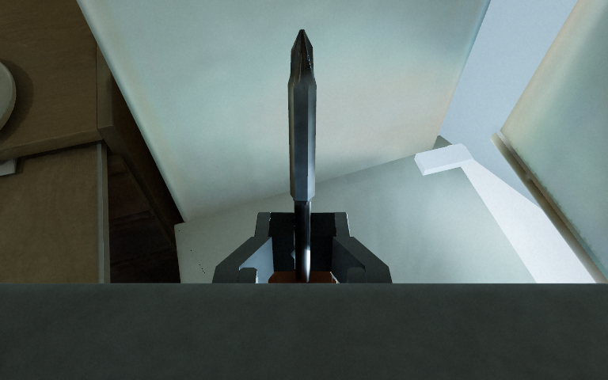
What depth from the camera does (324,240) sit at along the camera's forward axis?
0.502ft

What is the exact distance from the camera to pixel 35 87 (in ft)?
2.215

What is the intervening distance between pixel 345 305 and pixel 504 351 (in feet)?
0.132

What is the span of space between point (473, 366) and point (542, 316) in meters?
0.027

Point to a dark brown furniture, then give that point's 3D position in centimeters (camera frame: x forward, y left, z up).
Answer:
[123,235], at (82.7, 35.8, -9.0)

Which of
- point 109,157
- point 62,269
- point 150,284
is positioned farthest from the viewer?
point 109,157

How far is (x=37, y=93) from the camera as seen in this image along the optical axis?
2.188ft

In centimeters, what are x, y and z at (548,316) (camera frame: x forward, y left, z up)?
(11.1, -6.5, -3.3)

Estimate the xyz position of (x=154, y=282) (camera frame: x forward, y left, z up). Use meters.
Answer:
(1.019, 0.364, -0.225)

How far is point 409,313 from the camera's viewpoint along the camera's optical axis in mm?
111

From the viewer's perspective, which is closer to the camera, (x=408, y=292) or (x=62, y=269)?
(x=408, y=292)

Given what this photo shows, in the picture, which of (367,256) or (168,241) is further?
(168,241)

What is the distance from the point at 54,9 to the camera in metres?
0.795

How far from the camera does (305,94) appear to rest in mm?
131

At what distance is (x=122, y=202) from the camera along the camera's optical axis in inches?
29.30

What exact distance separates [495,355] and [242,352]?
61 millimetres

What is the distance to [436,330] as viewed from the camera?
0.107 meters

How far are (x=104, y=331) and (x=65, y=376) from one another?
1.3 cm
